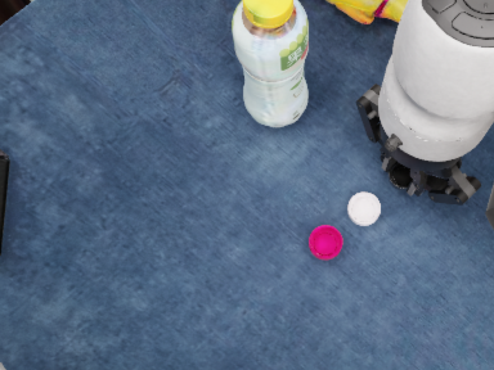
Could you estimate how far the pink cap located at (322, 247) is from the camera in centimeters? Approximately 77.0 cm
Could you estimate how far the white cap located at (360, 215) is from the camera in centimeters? Approximately 78.0 cm
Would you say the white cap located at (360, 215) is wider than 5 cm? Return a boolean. False
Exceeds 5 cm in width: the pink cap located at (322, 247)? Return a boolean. False
